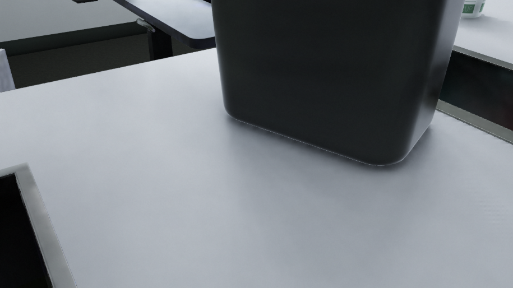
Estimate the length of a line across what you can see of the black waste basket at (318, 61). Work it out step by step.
Real size ~ 17.2 cm
Opposite edges: (213, 26), (455, 38)
Apparent size = sqrt((455 - 213)**2 + (38 - 26)**2) = 242 px
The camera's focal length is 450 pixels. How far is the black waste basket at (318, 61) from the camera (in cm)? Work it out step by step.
Depth = focal length * real size / apparent size = 450 * 17.2 / 242 = 32.0 cm
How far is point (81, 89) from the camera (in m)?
0.42
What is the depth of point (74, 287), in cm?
21.9
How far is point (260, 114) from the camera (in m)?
0.35
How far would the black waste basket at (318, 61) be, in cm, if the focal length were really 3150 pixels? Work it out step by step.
Depth = focal length * real size / apparent size = 3150 * 17.2 / 242 = 223.9 cm
